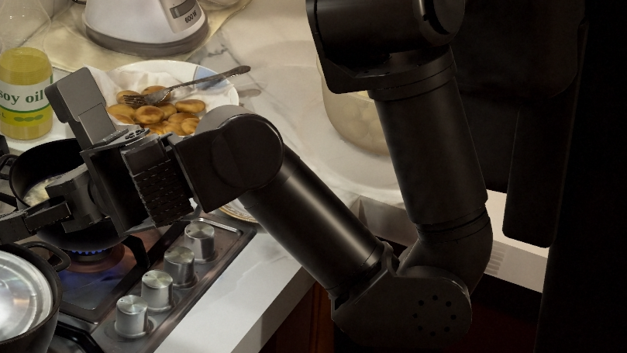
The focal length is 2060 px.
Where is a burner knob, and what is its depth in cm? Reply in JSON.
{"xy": [129, 323], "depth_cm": 247.5}
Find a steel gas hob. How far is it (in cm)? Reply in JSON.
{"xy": [226, 228], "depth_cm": 267.7}
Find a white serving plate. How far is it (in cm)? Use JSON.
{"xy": [179, 73], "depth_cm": 292.7}
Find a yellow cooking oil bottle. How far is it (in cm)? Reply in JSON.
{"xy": [12, 78], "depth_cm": 276.5}
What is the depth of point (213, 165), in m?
2.029
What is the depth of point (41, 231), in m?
2.532
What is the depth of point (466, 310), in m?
2.073
